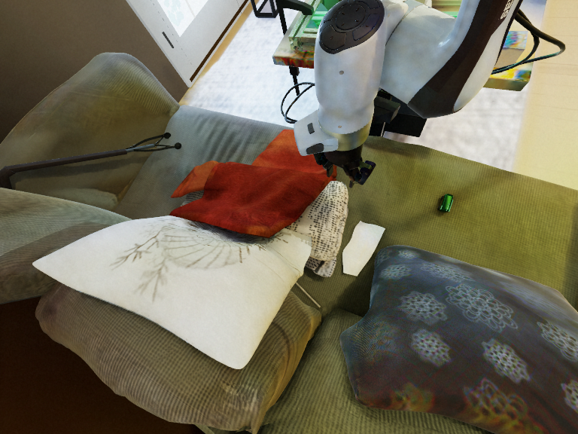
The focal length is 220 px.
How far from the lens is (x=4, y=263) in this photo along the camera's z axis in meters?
0.400

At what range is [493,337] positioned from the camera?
1.153 ft

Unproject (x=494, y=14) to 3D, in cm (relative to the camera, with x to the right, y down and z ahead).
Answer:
(18.4, -18.1, 19.7)

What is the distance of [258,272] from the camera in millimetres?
413

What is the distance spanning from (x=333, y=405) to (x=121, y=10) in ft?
7.360

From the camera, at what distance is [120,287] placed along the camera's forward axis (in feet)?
1.139

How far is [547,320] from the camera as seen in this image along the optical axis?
38.3 centimetres

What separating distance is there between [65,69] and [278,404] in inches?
76.75

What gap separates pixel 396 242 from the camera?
2.311 ft

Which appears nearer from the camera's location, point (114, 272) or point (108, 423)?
point (114, 272)

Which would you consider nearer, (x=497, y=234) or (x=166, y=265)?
(x=166, y=265)

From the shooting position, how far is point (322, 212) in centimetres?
64.4

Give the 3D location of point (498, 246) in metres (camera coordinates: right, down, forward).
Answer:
(0.601, 0.085, 0.630)

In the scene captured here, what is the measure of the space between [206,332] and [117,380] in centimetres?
19.0

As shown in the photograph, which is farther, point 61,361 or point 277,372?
point 61,361

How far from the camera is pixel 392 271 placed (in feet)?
1.770

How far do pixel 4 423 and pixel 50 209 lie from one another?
0.492 m
